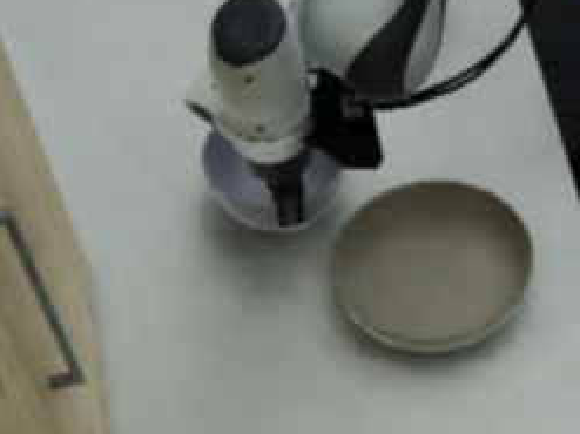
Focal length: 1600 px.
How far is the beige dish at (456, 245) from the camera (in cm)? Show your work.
Real span ≈ 21.7 cm
Edge pixels: (331, 266), (532, 266)
Apparent span = 532 - 331 = 201 px
Distance from the camera = focal length × real span / apparent span = 1600 × 21.7 / 201 = 172.7 cm
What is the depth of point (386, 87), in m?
1.462
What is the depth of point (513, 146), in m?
1.844
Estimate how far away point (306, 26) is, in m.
1.471
